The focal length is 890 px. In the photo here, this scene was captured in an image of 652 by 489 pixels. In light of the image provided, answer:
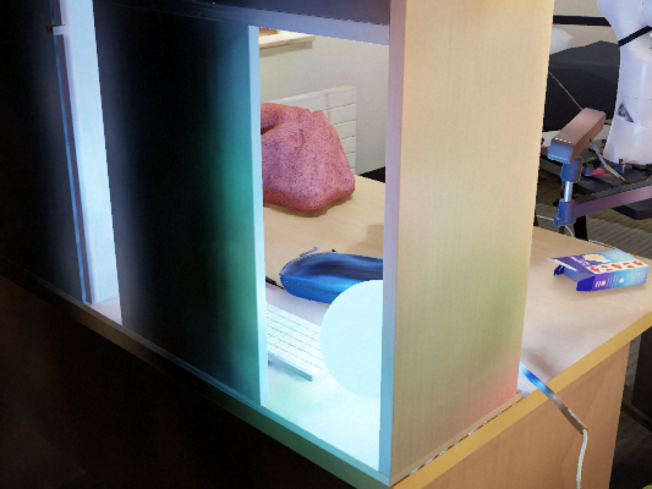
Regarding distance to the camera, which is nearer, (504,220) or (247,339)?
(504,220)

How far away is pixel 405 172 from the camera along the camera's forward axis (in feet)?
2.720

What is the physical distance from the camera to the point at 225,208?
1.023m

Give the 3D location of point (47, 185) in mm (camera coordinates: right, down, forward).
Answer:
(-417, -89, 1327)

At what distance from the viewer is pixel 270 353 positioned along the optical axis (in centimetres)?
117.9

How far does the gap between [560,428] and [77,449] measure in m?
0.923

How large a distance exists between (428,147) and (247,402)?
1.419ft

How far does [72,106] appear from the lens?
1.225 metres

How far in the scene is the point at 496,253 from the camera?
3.221 ft

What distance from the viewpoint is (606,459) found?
4.801 feet

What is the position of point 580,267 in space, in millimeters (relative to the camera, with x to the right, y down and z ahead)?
(405, 36, 1420)

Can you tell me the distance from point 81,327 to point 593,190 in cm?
101.1

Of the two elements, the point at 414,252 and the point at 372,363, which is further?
the point at 372,363

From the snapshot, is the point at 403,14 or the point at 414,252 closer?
the point at 403,14

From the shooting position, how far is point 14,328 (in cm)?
176.9

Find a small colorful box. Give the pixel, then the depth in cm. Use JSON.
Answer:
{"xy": [608, 263], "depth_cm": 143.9}

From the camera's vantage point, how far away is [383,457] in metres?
0.950

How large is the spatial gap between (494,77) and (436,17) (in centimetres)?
12.0
